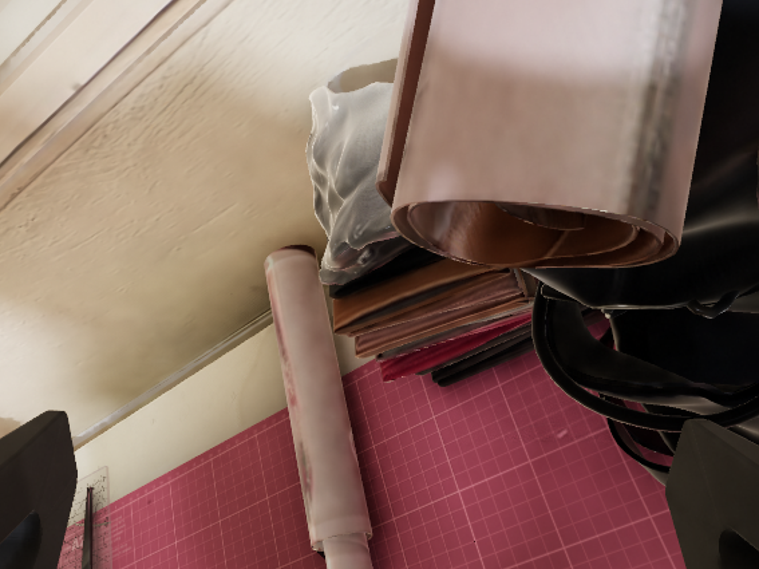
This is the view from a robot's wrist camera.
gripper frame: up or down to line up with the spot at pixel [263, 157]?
down
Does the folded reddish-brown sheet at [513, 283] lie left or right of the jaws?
right
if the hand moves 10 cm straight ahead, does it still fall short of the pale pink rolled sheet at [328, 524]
Yes
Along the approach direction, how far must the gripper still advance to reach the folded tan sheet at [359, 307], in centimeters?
28
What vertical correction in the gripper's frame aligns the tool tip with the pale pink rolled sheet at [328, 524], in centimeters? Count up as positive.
-30
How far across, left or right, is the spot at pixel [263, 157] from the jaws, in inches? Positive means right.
-2
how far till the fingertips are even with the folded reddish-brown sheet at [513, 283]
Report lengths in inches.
10
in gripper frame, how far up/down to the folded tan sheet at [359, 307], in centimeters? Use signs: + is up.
-15
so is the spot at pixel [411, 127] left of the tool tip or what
No
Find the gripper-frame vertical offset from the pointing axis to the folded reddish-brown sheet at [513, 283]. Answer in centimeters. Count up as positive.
-12
